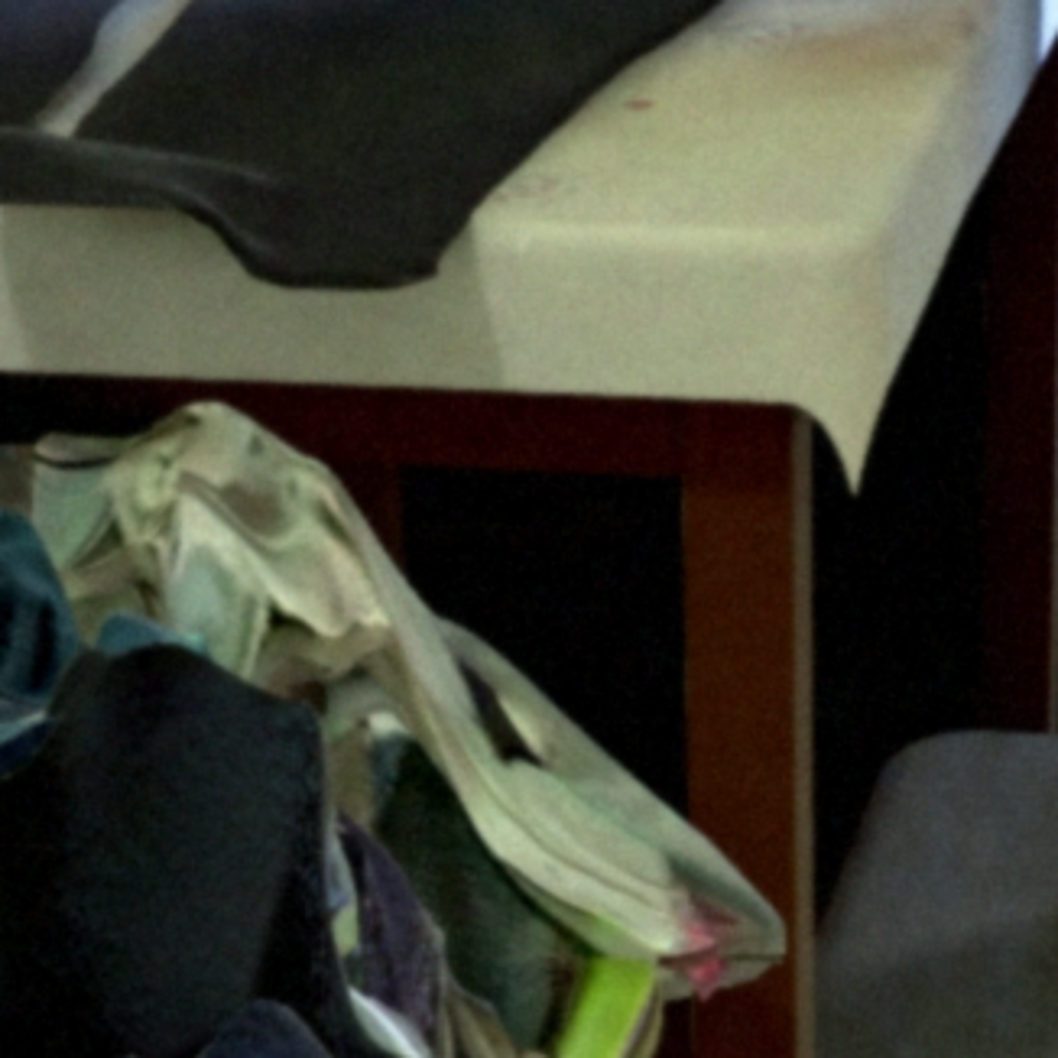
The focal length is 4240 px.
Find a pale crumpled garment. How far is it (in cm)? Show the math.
Position in the image: (520, 770)
Endpoints: (51, 433), (784, 929)
Size in the image = √((784 - 51)² + (929 - 433)²) = 885 px
Physical size ≈ 34.7 cm
Distance = focal length · physical size / size in the image = 4240 · 34.7 / 885 = 166.2 cm
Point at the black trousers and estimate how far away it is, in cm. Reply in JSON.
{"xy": [485, 4], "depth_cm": 187.5}
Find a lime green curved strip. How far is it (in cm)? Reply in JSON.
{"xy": [615, 1056], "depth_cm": 149.0}
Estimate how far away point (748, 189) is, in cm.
161.7
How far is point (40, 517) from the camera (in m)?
1.626
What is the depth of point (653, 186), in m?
1.625
